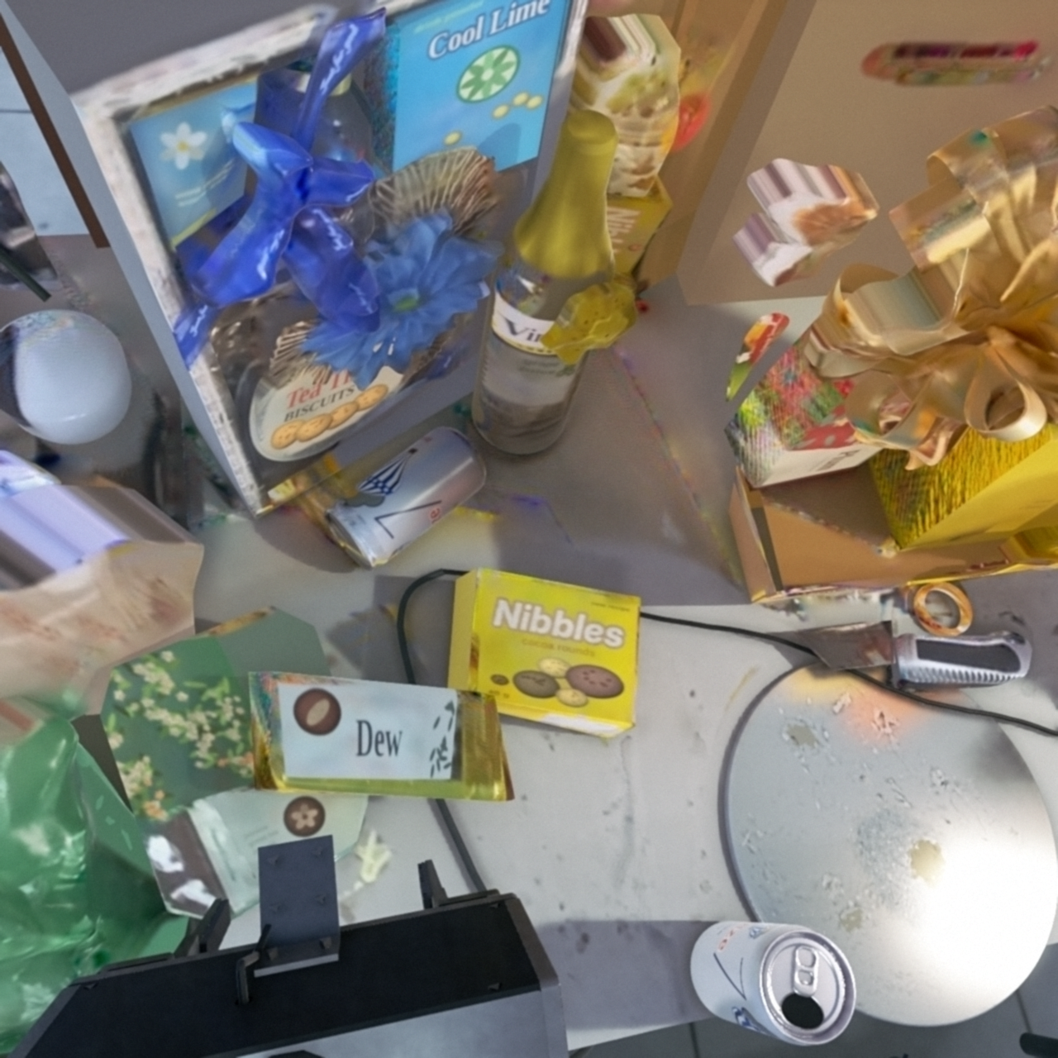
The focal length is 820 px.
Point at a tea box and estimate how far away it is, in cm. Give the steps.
Position in the image: (406, 741)
Edges: (252, 731), (503, 741)
Size in the image = √((503 − 252)² + (741 − 731)²) = 251 px
True size ≈ 14.7 cm
Distance from the camera = focal length × true size ÷ size in the image = 820 × 14.7 ÷ 251 = 48.0 cm
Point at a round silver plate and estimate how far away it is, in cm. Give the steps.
Position in the image: (920, 852)
Edges: (724, 796), (1055, 909)
Size in the image = √((1055 − 724)² + (909 − 796)²) = 350 px
True size ≈ 24.9 cm
Distance from the camera = focal length × true size ÷ size in the image = 820 × 24.9 ÷ 350 = 58.3 cm
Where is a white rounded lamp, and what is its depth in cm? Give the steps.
Position in the image: (55, 350)
Edges: (66, 310), (66, 443)
Size in the image = 443 − 310 = 133 px
True size ≈ 9.9 cm
Distance from the camera = focal length × true size ÷ size in the image = 820 × 9.9 ÷ 133 = 61.0 cm
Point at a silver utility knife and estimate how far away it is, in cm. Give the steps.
Position in the image: (929, 669)
Edges: (908, 689), (913, 634)
Size in the image = √((913 − 908)² + (689 − 634)²) = 55 px
True size ≈ 4.3 cm
Distance from the camera = focal length × true size ÷ size in the image = 820 × 4.3 ÷ 55 = 64.1 cm
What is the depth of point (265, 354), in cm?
50.3
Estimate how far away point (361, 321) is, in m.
0.496
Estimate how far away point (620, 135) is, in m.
0.534
